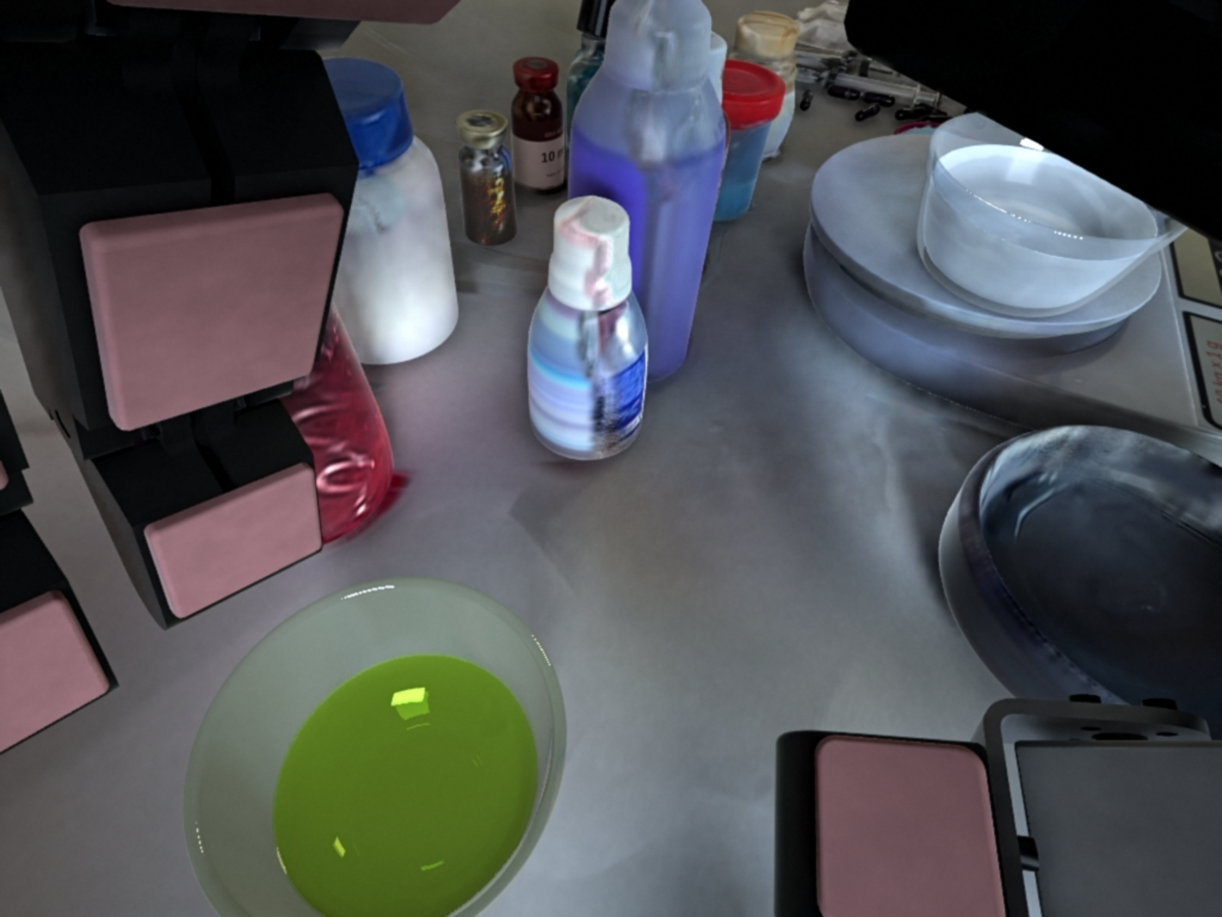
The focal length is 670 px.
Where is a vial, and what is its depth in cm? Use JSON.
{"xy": [487, 182], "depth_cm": 28.1}
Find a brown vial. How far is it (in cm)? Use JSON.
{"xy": [526, 122], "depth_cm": 30.8}
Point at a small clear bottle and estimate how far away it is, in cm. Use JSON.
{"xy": [593, 410], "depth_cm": 21.0}
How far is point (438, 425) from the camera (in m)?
0.24
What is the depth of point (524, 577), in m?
0.20
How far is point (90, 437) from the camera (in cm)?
8.4
